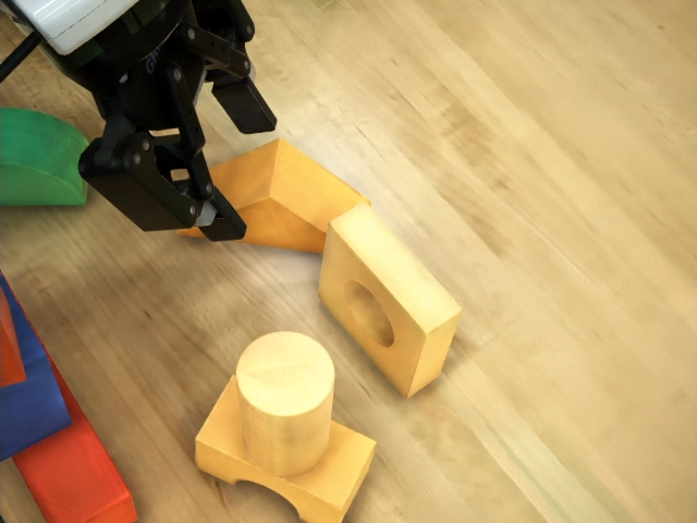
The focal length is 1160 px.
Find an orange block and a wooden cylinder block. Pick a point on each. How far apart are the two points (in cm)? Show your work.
Orange block: at (354, 281), depth ≈ 58.2 cm
Wooden cylinder block: at (282, 397), depth ≈ 46.3 cm
Difference across the image ≈ 5.3 cm
Depth difference = 58.2 - 46.3 = 11.9 cm
Straight-line distance = sqrt(difference across the image^2 + depth difference^2) = sqrt(5.3^2 + 11.9^2) = 13.0 cm
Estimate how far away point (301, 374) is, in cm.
46.9
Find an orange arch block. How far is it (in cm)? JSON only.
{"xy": [224, 434], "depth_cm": 53.3}
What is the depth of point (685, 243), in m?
0.652
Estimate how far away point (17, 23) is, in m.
0.476
